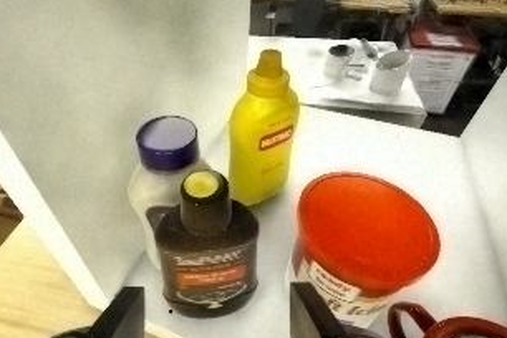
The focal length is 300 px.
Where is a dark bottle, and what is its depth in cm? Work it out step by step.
Location: (189, 269)
Edge pixels: (160, 264), (256, 255)
Span in pixels = √((256 − 160)² + (264 − 255)²) = 96 px
True span ≈ 6.8 cm
Depth = focal length × true span / span in pixels = 300 × 6.8 / 96 = 21.2 cm
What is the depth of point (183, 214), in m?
0.177
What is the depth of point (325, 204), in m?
0.217
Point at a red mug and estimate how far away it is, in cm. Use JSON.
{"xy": [461, 327], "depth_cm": 19.1}
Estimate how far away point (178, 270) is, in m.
0.211
